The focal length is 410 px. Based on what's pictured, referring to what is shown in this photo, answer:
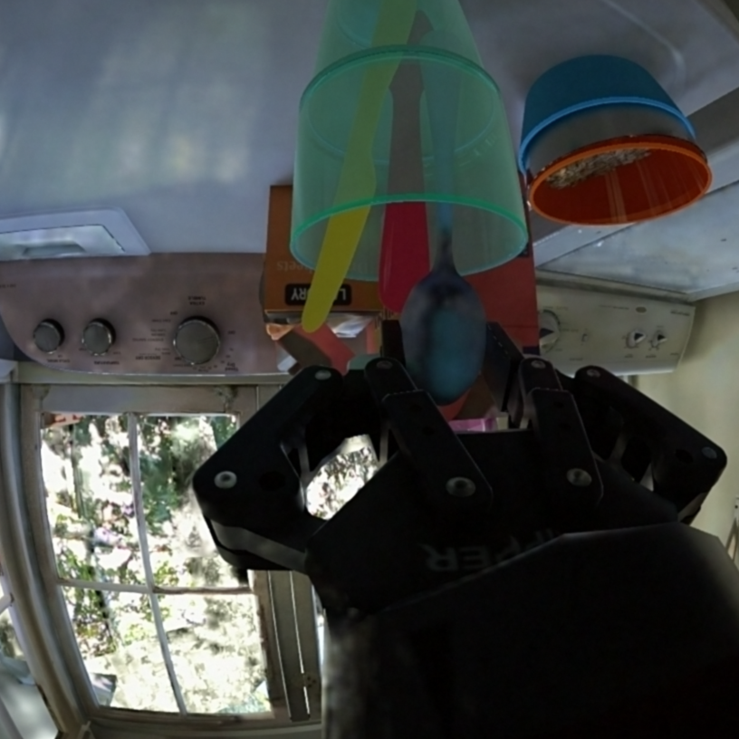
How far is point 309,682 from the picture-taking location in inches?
32.70

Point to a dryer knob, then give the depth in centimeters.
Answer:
(103,331), 49.4 centimeters

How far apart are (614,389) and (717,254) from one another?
1.972 feet

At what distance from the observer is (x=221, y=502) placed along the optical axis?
7.6 cm

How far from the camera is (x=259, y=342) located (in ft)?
1.92

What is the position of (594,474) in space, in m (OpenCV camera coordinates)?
(0.047, 0.022, 0.075)

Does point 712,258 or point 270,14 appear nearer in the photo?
point 270,14

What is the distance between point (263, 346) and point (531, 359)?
1.671 ft

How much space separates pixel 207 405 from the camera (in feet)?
2.71

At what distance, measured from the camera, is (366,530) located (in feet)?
0.24

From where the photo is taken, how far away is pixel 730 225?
1.152 ft

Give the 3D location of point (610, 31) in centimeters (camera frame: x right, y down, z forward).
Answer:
(13.2, -18.5, 14.1)

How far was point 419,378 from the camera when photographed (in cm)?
16.4

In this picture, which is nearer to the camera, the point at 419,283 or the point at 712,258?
the point at 419,283

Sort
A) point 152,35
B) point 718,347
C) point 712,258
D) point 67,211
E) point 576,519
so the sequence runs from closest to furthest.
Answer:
point 576,519
point 152,35
point 67,211
point 712,258
point 718,347

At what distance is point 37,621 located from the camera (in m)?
0.61

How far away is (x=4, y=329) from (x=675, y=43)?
110.0cm

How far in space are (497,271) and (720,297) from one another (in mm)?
941

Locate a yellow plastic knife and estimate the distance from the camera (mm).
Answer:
(330, 258), 162 mm

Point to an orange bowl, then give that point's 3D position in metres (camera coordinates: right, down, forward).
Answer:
[670, 180], at (0.207, -0.128, 0.207)
